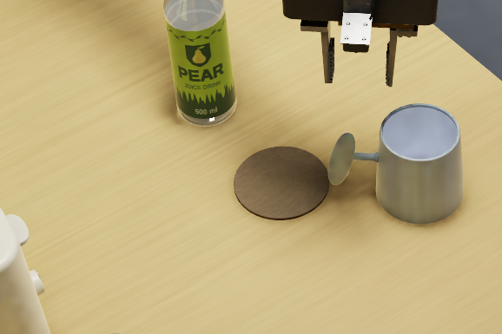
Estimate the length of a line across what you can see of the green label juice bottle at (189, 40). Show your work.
Actual size ≈ 6.4 cm
Edges: (168, 43), (228, 36)
Size in the image = √((228 - 168)² + (43 - 36)²) = 60 px
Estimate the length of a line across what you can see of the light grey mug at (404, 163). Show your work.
Actual size ≈ 13.4 cm
Edges: (329, 163), (462, 163)
Size in the image = 462 - 329 = 133 px
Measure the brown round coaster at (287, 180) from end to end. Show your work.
Actual size ≈ 10.1 cm
Edges: (233, 183), (329, 183)
Size in the image = 329 - 233 = 96 px
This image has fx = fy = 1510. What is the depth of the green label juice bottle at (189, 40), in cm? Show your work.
Depth = focal length · actual size / size in the image = 1510 · 6.4 / 60 = 161.1 cm
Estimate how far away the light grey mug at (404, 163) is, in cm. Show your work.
Depth = focal length · actual size / size in the image = 1510 · 13.4 / 133 = 152.1 cm
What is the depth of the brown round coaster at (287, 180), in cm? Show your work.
Depth = focal length · actual size / size in the image = 1510 · 10.1 / 96 = 158.9 cm
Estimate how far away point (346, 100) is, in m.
1.685
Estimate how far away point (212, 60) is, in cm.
161.2
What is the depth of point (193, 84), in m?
1.636
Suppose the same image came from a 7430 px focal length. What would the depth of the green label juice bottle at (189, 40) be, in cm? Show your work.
Depth = focal length · actual size / size in the image = 7430 · 6.4 / 60 = 792.5 cm
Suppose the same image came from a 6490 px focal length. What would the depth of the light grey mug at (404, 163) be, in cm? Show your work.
Depth = focal length · actual size / size in the image = 6490 · 13.4 / 133 = 653.9 cm
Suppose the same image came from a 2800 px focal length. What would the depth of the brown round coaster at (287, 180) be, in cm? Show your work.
Depth = focal length · actual size / size in the image = 2800 · 10.1 / 96 = 294.6 cm
